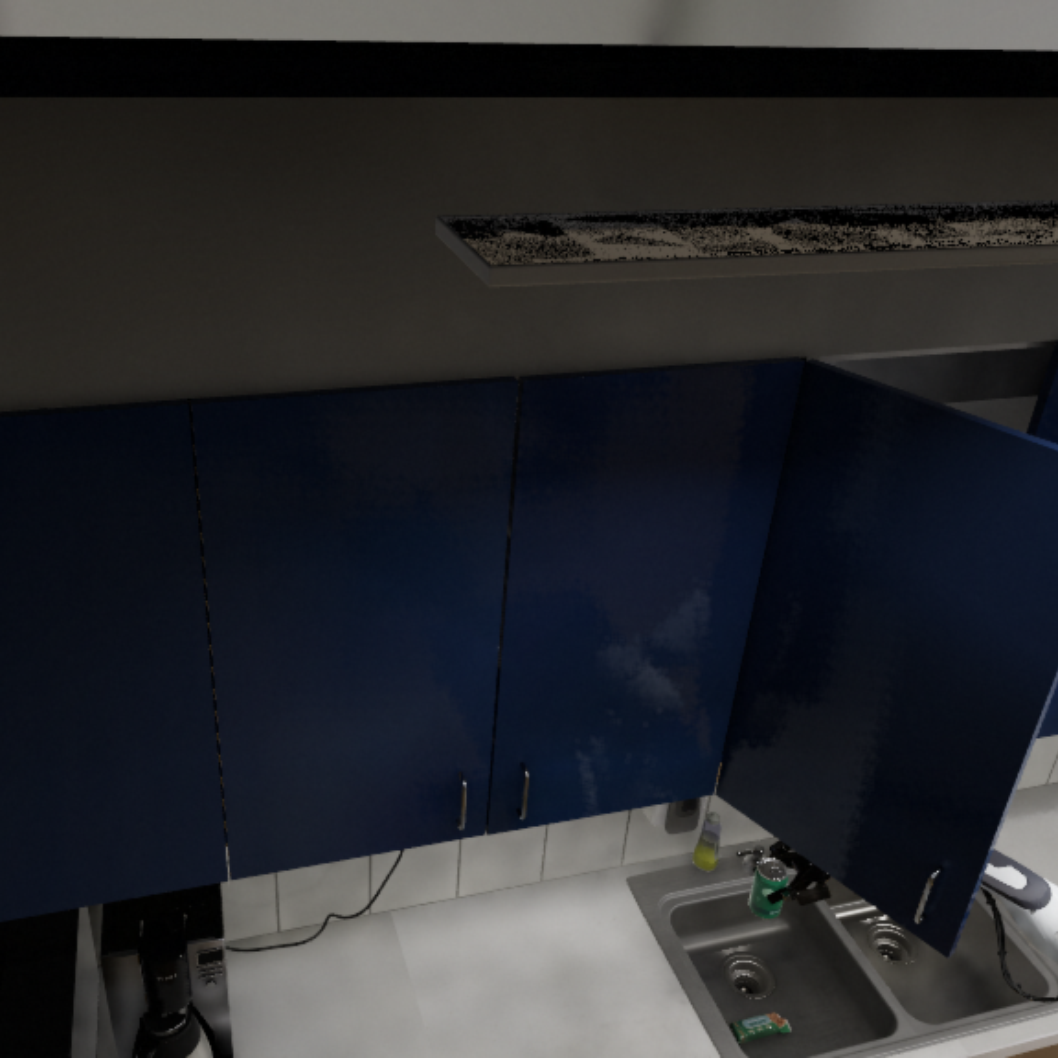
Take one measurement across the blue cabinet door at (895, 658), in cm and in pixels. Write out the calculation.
Physical size ≈ 45.4 cm
Endpoints: (754, 604), (1044, 715)
Size in the image = √((1044 - 754)² + (715 - 604)²) = 311 px
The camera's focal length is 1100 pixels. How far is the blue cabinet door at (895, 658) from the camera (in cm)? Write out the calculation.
Depth = focal length · physical size / size in the image = 1100 · 45.4 / 311 = 160.6 cm
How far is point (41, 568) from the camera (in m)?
1.431
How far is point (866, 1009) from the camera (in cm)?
237.6
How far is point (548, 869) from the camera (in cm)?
254.0
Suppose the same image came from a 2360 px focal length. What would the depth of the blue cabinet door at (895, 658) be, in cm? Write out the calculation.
Depth = focal length · physical size / size in the image = 2360 · 45.4 / 311 = 344.5 cm
